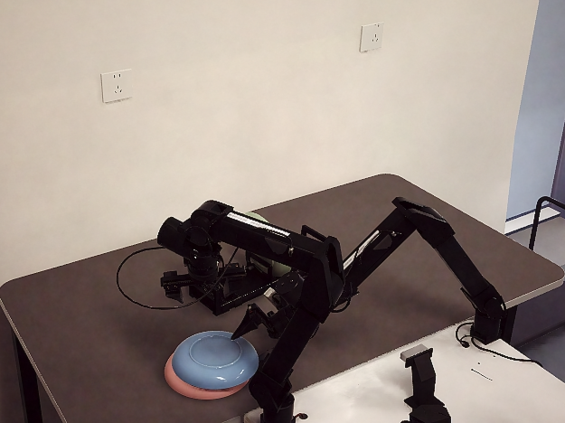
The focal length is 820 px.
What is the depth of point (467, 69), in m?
2.838
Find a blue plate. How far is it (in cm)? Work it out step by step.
Position in the image: (232, 358)
Edges: (171, 360), (258, 360)
Span in pixels = 258 - 171 = 87 px
Actual span ~ 19.3 cm
Distance from the camera = focal length * actual span / span in pixels = 820 * 19.3 / 87 = 181.9 cm
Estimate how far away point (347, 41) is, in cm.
248.2
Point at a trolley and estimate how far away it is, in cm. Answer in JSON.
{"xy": [536, 310], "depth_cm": 318.7}
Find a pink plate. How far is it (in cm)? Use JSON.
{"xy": [212, 394], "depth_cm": 177.2}
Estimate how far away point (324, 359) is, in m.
1.907
